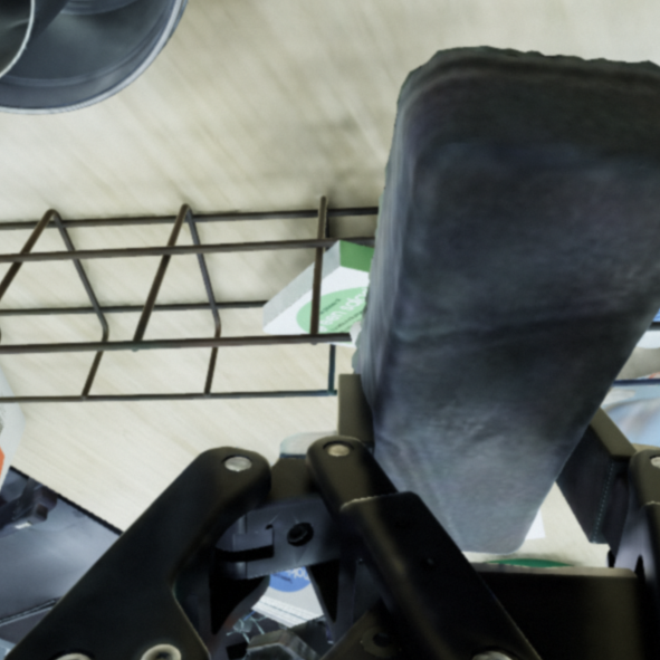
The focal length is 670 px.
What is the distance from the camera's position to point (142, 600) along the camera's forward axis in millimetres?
85

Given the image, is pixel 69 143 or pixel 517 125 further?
pixel 69 143

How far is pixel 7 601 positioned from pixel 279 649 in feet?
1.14

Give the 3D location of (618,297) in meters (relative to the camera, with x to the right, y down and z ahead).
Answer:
(0.050, -0.006, 0.115)

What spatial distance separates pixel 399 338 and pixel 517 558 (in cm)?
53.2

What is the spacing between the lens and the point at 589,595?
9.3cm

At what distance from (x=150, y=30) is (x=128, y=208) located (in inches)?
5.55

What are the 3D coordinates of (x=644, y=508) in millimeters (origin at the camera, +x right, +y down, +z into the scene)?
(50, 28, 104)

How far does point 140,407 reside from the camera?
45.3cm

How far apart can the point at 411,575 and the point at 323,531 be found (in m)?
0.04

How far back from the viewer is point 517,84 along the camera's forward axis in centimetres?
10.9

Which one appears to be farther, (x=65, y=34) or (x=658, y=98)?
(x=65, y=34)

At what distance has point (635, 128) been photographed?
0.337 ft

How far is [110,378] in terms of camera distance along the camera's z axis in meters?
0.43

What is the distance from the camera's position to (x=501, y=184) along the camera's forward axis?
0.10 m

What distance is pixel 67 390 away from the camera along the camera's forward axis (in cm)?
44.3
